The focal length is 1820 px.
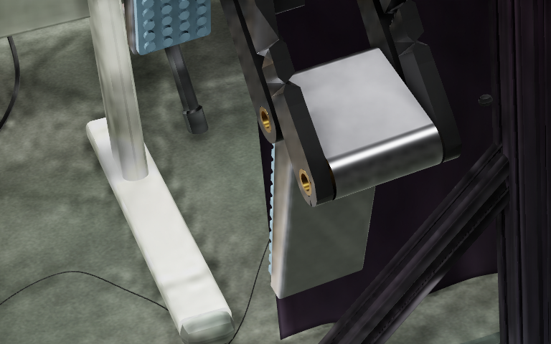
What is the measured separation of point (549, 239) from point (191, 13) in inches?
57.27

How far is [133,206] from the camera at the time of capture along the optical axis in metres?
2.353

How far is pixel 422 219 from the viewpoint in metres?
2.130

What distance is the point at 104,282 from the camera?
7.503 ft

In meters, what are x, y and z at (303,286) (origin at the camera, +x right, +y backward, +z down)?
(0.007, -0.453, 0.028)

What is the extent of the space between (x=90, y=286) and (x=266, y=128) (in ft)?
6.241

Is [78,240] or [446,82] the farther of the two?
[78,240]

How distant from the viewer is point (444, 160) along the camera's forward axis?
1.294 feet

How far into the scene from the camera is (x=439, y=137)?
391mm

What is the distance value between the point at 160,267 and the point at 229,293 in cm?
9.1

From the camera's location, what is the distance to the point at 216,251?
2.319m

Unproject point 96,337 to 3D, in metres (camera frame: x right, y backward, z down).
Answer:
(-0.216, -2.194, 0.200)

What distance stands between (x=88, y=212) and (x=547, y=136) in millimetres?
779

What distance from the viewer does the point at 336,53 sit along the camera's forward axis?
1.960 m

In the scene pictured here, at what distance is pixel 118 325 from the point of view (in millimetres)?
2211

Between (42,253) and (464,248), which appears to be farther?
(42,253)

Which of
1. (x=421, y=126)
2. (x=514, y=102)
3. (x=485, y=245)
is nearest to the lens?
(x=421, y=126)

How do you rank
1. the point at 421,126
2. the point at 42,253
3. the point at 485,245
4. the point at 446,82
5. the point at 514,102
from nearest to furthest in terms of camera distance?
1. the point at 421,126
2. the point at 514,102
3. the point at 446,82
4. the point at 485,245
5. the point at 42,253

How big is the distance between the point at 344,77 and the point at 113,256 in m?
1.948

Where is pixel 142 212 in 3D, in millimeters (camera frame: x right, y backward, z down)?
(-171, -2339, 52)

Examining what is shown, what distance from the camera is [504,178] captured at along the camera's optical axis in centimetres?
191.0

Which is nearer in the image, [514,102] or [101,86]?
[514,102]

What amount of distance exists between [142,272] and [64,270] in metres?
0.102
